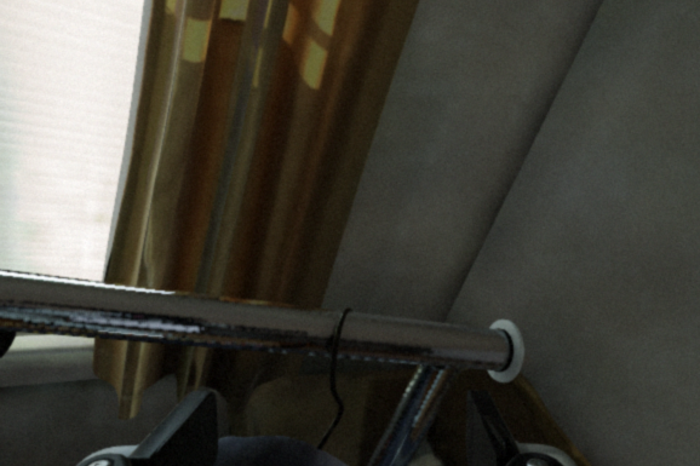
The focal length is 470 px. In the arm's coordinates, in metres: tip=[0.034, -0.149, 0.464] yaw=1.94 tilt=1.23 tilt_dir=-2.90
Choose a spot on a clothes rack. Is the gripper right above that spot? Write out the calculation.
Clothes rack: pixel (96, 311)
Where the gripper would land: below the image
Gap right in the image ≈ -0.102 m
Gap up in the image ≈ 0.052 m
Image right, in the arm's axes = (cos(yaw), sin(yaw)) = (cos(1.94), sin(1.94)) = (-0.361, 0.933)
Image up, in the arm's axes = (-sin(yaw), cos(yaw)) = (-0.933, -0.361)
Move = gap right × image right + gap up × image up = -0.102 × (-0.361, 0.933) + 0.052 × (-0.933, -0.361) = (-0.012, -0.114) m
Goal = tip + move = (0.034, -0.149) + (-0.012, -0.114) = (0.022, -0.263) m
Length of the move = √((-0.012)² + (-0.114)²) = 0.115 m
Lined up (within 0.02 m)? 0.115 ≥ 0.02, so no
